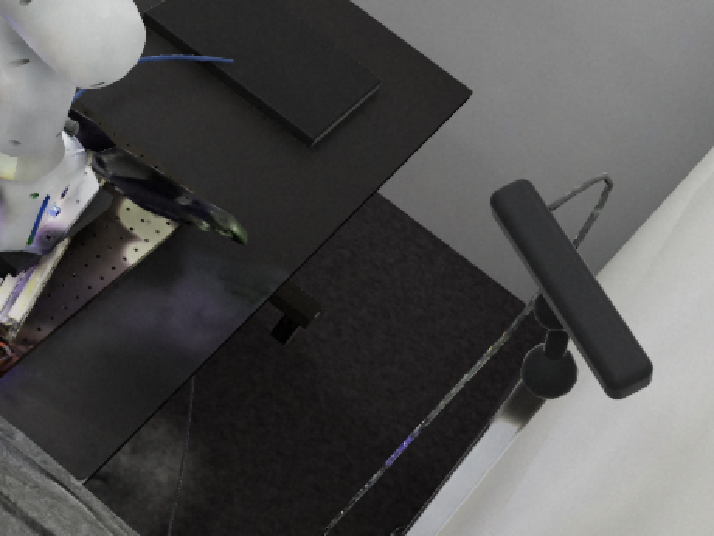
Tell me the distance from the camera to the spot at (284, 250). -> 5.6ft.
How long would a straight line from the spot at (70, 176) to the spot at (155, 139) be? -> 1.1ft.
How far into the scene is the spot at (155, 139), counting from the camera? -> 5.7ft.
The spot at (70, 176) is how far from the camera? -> 4.7ft.
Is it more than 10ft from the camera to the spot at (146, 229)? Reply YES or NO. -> NO.
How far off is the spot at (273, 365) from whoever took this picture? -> 8.3ft.
